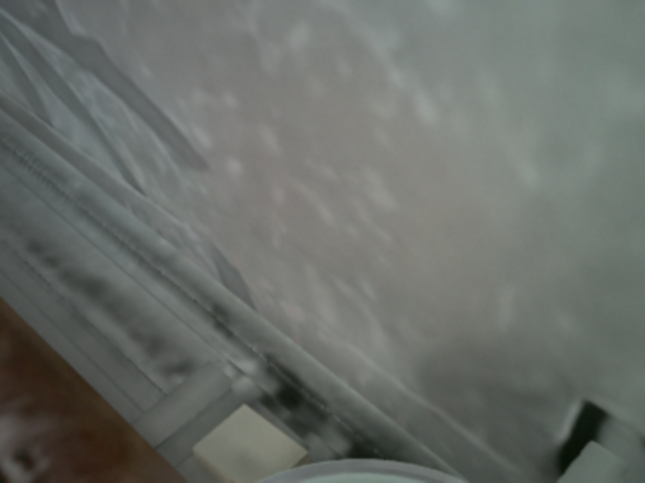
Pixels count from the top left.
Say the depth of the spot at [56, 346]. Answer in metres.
Approximately 0.269 m
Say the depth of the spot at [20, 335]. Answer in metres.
Approximately 0.223 m
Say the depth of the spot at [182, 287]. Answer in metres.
Approximately 0.285 m
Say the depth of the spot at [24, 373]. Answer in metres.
Approximately 0.214 m
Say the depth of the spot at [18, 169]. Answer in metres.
Approximately 0.346 m
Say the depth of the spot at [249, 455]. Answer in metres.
Approximately 0.199 m
